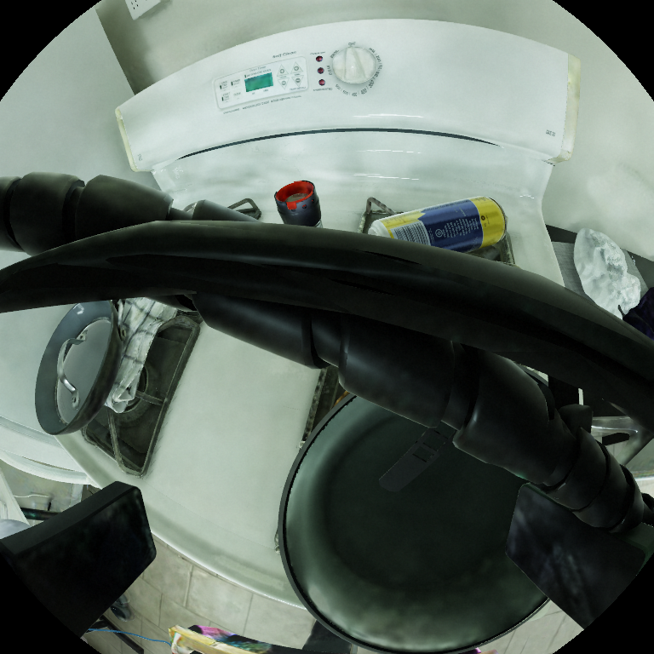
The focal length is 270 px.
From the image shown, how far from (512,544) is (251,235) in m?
0.078

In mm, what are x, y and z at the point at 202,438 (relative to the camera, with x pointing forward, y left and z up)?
(255, 133, -120)

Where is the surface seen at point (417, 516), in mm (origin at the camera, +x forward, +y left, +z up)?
(153, -64, -133)

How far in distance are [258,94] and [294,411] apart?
1.350 ft

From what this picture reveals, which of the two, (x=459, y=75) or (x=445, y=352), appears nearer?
(x=445, y=352)

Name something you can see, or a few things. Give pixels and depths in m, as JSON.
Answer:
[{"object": "oven knob", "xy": [355, 61], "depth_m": 0.204}, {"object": "crumpled white cloth", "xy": [605, 256], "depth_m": 0.391}, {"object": "grate", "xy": [195, 327], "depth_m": 0.323}]

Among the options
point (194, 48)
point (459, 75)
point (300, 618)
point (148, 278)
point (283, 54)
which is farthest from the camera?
point (300, 618)

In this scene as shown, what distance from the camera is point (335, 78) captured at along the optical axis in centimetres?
24.3

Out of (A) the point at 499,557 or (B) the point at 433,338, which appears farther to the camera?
(A) the point at 499,557

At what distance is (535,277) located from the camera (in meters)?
0.017

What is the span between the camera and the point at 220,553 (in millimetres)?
190

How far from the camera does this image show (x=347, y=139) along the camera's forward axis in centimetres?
35.0

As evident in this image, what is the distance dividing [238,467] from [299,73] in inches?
18.50

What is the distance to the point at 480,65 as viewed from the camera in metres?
0.177

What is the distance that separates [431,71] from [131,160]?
1.804 feet

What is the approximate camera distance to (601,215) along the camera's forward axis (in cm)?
42.5

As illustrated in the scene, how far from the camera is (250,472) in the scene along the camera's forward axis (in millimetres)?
232

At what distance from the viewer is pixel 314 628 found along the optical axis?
1.117ft
